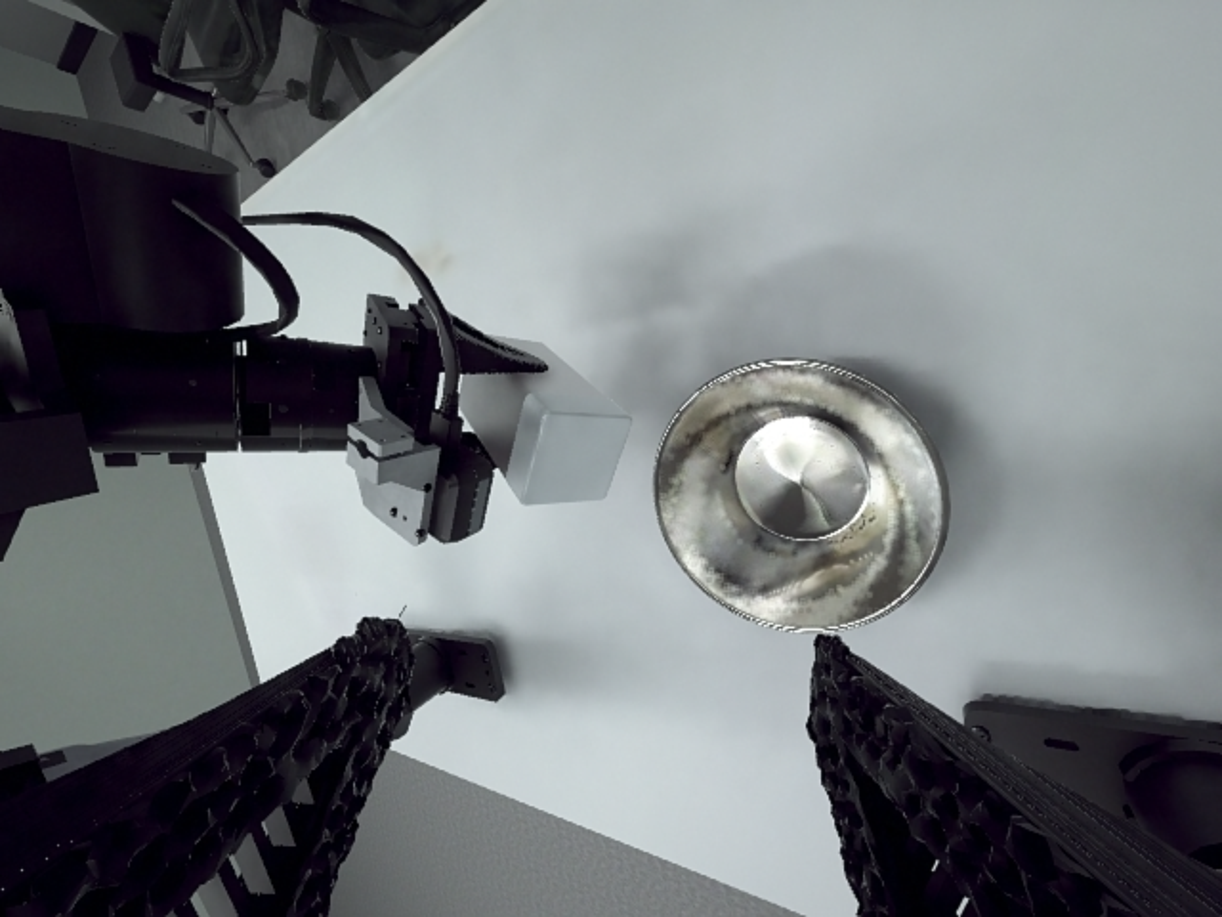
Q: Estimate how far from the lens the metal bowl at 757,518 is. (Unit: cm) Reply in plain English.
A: The z-distance from the camera to the metal bowl at 757,518 is 36.4cm.
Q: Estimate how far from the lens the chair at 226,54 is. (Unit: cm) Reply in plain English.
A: The z-distance from the camera to the chair at 226,54 is 119.9cm.
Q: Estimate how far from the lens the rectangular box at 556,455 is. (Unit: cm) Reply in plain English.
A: The z-distance from the camera to the rectangular box at 556,455 is 26.3cm.
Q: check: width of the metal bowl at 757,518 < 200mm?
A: yes
